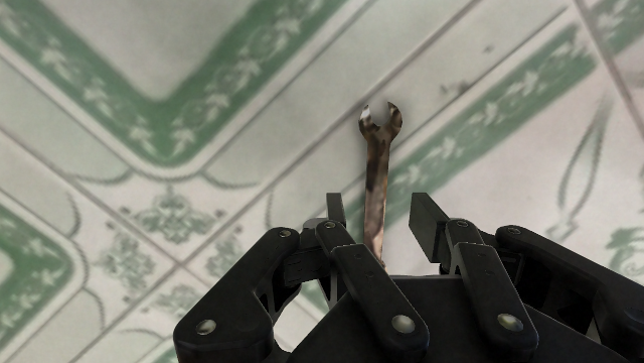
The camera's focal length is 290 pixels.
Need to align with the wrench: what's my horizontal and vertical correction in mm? right 7mm / down 20mm
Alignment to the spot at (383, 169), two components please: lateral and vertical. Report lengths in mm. right 9mm / up 16mm
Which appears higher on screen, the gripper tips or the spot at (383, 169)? the spot at (383, 169)
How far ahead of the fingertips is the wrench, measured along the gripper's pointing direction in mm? 21mm
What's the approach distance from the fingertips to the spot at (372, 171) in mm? 21mm
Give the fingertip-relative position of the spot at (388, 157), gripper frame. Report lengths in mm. right 11mm / up 24mm / forward 21mm
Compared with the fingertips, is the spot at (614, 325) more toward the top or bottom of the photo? bottom
